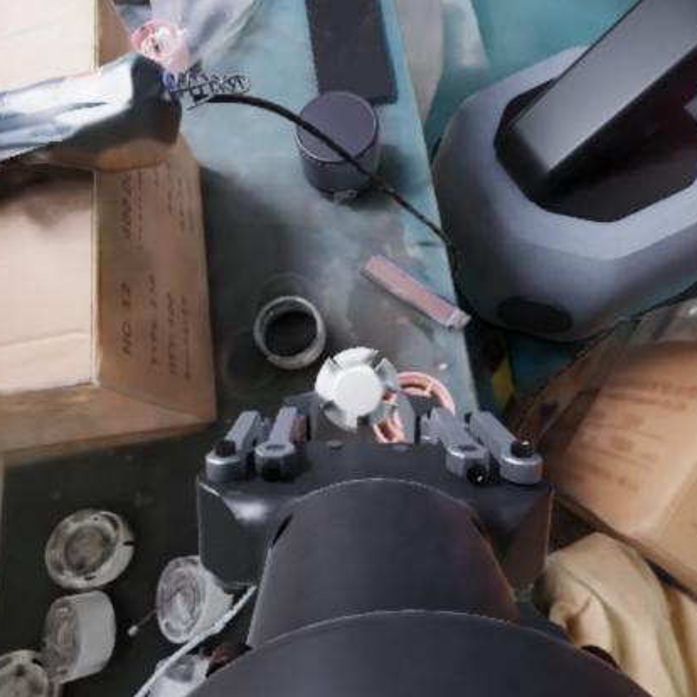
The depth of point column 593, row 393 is 37.3 in.
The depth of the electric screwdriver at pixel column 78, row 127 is 8.1 in.
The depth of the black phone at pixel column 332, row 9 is 19.3 in.
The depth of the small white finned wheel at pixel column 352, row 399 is 9.1 in.
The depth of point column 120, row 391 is 9.3 in.
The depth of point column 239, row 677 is 1.7 in.
